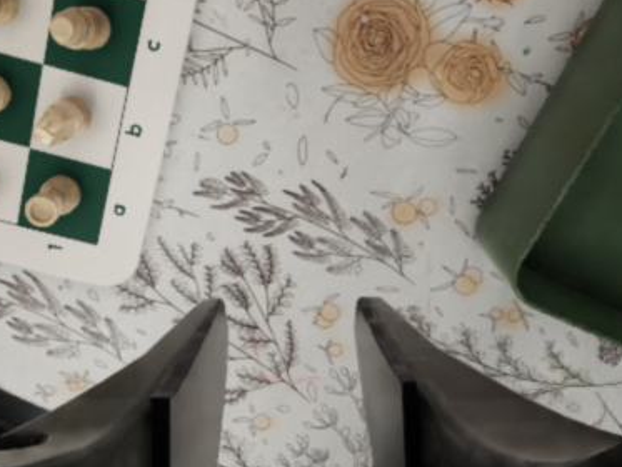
Operator: What distance separates the surface at (140, 2) from the camera? (Unit: millimeters) Leave out the unit.
Robot: 275
Operator: Tell me the distance from the viewpoint to the surface at (257, 77). (Unit: millimeters) Leave out the unit.
Robot: 290
Operator: distance from camera to the surface at (102, 22)? (Unit: millimeters) Leave out the unit.
Robot: 268
